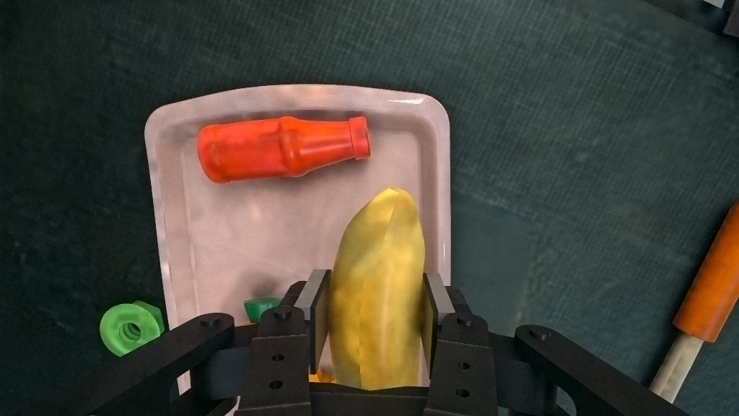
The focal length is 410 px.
Give the fingertip-relative position of the red toy at (322, 145), gripper frame.
(a) right 2.5 cm, up 5.6 cm, forward 4.3 cm
(b) left 2.5 cm, up 5.6 cm, forward 4.3 cm
(c) left 2.5 cm, down 5.6 cm, forward 4.3 cm
(d) right 2.5 cm, down 5.6 cm, forward 4.3 cm
b

